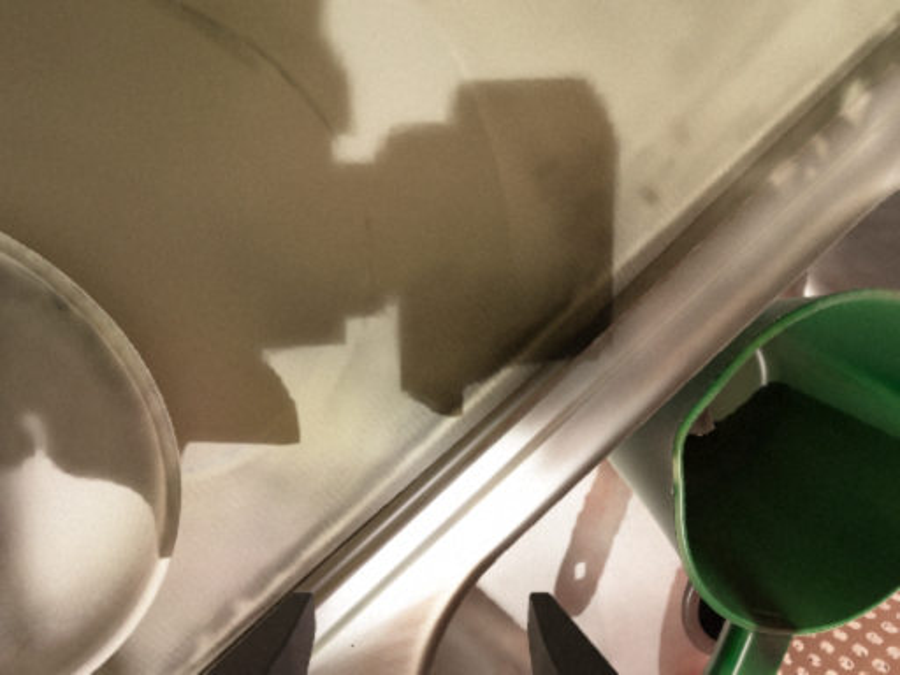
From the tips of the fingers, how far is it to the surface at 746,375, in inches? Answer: around 11.0 in
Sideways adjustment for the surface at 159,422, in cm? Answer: left 5.5 cm
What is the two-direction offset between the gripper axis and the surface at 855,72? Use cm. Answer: right 12.9 cm, then up 12.1 cm
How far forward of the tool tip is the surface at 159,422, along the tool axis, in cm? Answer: around 1.1 cm
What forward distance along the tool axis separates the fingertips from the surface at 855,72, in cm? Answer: around 8.0 cm
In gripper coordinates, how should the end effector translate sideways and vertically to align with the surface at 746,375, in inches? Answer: right 7.4 in, then down 0.7 in
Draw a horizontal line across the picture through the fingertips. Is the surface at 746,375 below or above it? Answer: above
